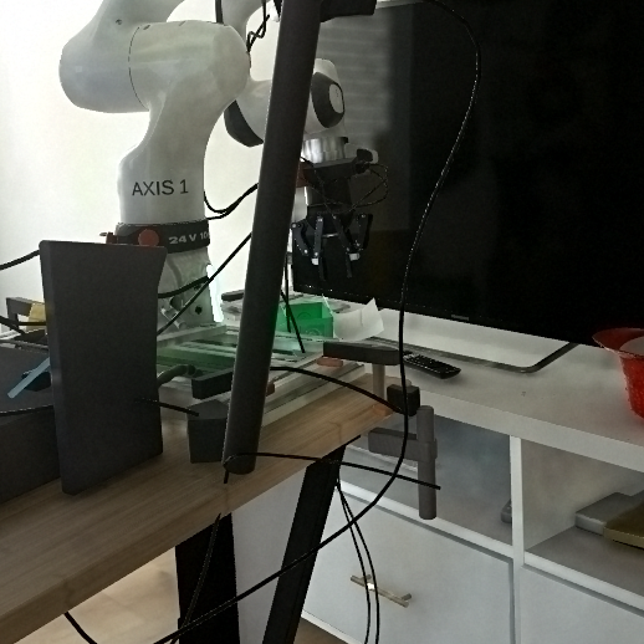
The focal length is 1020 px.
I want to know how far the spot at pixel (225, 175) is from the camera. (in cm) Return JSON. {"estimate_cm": 267}
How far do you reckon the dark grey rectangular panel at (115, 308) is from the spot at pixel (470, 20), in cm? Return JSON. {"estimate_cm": 101}
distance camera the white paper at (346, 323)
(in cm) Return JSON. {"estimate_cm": 195}
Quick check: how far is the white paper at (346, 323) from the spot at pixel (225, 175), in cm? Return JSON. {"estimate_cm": 87}
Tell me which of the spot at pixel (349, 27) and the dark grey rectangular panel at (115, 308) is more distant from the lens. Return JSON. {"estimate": "spot at pixel (349, 27)"}
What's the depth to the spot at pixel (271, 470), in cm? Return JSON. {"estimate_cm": 101}
